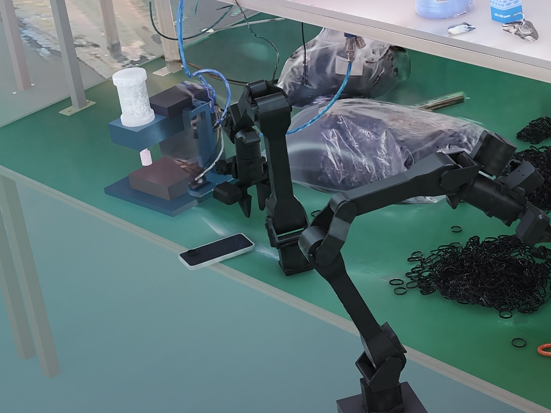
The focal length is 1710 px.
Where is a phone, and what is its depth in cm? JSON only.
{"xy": [224, 246], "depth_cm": 382.1}
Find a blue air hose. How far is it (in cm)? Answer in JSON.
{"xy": [326, 110], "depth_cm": 398.0}
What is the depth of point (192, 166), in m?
4.116
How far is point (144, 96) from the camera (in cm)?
402.3
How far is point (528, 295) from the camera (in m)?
3.398
